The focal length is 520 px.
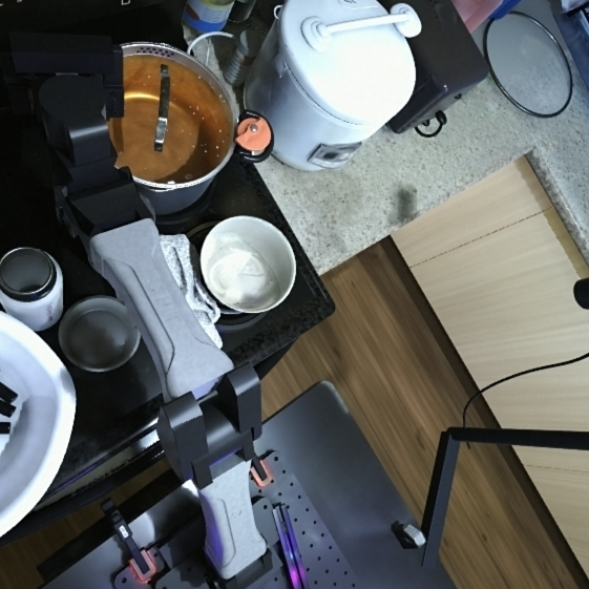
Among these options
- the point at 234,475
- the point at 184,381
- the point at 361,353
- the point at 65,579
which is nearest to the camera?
the point at 184,381

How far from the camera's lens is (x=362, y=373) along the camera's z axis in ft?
6.536

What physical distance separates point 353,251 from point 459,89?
0.384 metres

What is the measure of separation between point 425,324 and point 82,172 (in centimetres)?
181.7

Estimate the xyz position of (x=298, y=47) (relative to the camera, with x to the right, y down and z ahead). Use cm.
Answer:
(0.7, -38.9, 81.6)

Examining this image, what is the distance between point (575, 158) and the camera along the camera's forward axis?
1409mm

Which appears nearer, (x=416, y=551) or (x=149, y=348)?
(x=149, y=348)

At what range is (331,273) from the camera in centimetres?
202.7

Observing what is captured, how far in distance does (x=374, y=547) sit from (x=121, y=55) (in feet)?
2.864

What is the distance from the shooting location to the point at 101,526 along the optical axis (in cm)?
146.8

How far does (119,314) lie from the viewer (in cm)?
80.9

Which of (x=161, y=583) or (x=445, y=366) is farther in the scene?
(x=445, y=366)

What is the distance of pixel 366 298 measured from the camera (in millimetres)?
2068

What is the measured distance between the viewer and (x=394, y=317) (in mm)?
2100

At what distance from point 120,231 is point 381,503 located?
716 mm

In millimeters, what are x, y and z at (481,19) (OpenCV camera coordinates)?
(433, -638, 1195)

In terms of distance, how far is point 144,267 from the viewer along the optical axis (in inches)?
19.94
